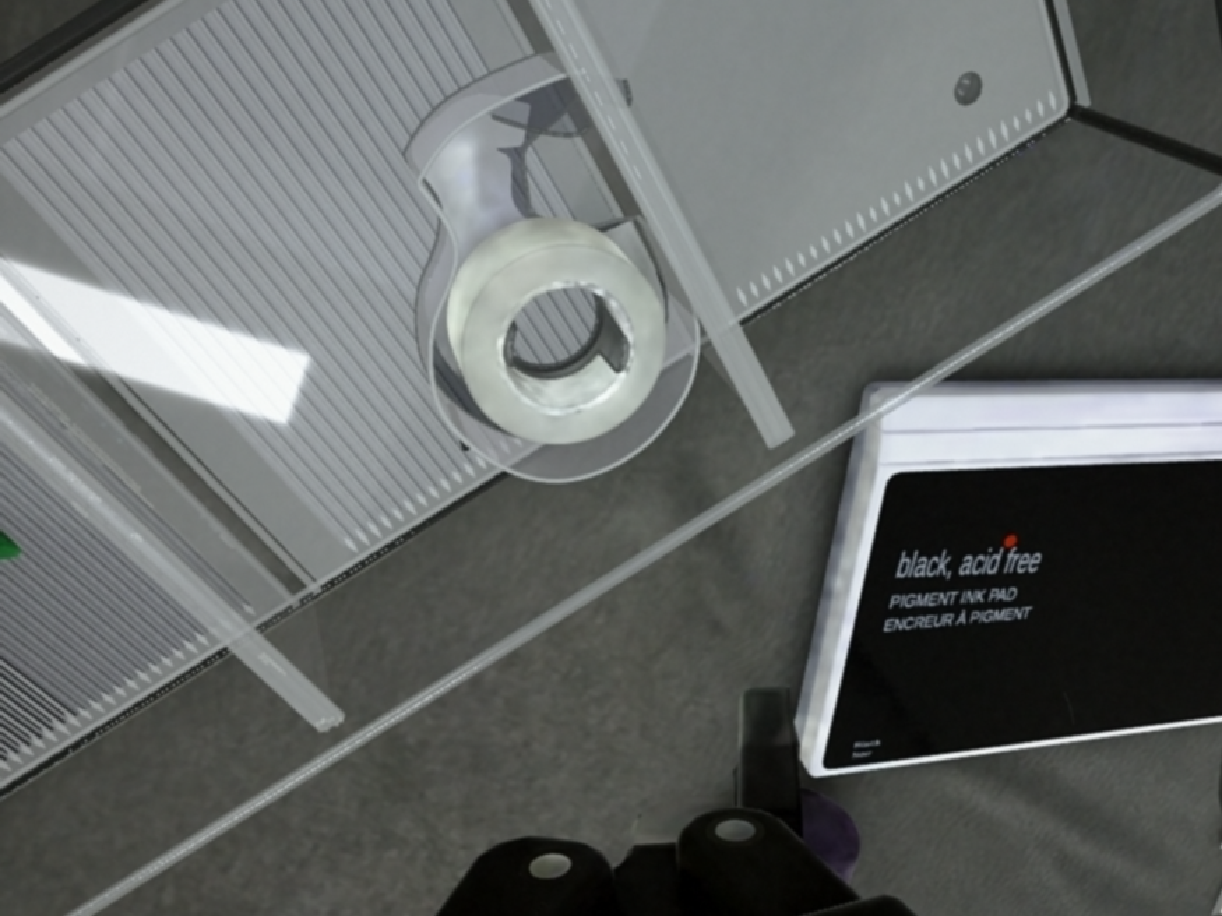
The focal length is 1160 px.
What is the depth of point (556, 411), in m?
0.247
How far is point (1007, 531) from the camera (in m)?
0.320
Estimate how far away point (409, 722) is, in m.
0.304
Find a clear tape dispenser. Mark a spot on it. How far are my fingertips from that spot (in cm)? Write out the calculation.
Where the fingertips would meet: pixel (1002, 729), depth ≈ 16.7 cm
Clear tape dispenser: pixel (525, 441), depth ≈ 26.8 cm
Forward = object depth - fingertip depth = 26.8 - 16.7 = 10.1 cm
Right of the fingertips ≈ -8.5 cm
Down from the fingertips ≈ -5.5 cm
Straight-line distance = √(forward² + right² + down²) = √(10.1² + (-8.5)² + (-5.5)²) = 14.3 cm
